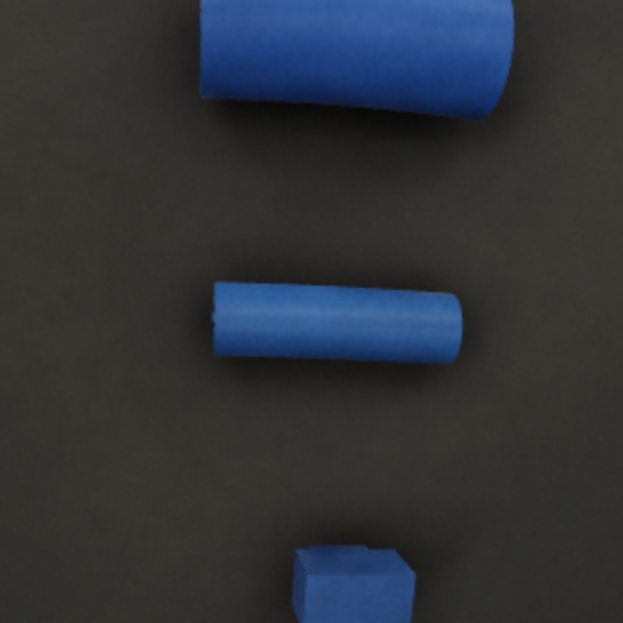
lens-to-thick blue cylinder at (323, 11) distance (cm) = 12
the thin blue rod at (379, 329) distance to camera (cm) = 14
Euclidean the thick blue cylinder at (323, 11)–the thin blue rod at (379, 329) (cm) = 6
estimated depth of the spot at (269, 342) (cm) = 14
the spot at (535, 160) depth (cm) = 16
